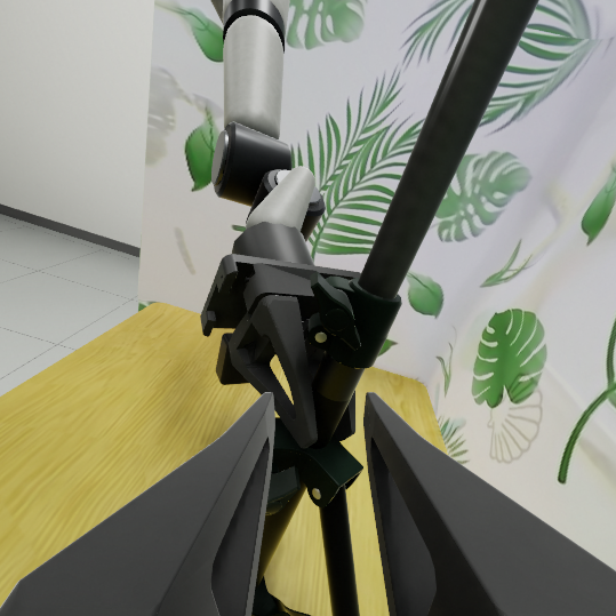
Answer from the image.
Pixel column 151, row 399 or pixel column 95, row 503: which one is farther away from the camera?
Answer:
Pixel column 151, row 399 is further away.
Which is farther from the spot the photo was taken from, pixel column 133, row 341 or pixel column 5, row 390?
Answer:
Pixel column 5, row 390, I'd say.
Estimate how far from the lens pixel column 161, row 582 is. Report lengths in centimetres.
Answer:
3.7 centimetres or so.
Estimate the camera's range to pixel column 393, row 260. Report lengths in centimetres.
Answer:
Roughly 13.5 centimetres from the viewpoint.
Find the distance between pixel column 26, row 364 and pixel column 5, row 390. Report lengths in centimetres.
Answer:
Looks like 16.8 centimetres.
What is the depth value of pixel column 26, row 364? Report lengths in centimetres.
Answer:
Pixel column 26, row 364 sits about 137.1 centimetres away.
